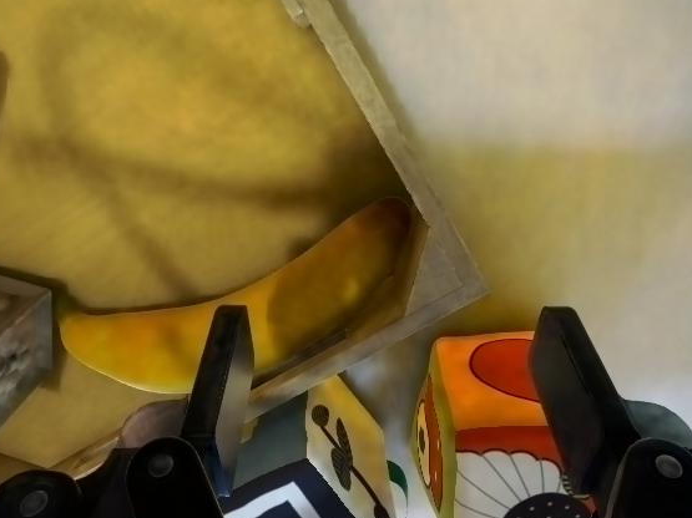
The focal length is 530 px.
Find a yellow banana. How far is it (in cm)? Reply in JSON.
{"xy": [298, 320], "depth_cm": 23.2}
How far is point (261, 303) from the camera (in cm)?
23.6
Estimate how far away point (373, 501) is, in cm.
24.2
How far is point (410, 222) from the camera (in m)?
0.242
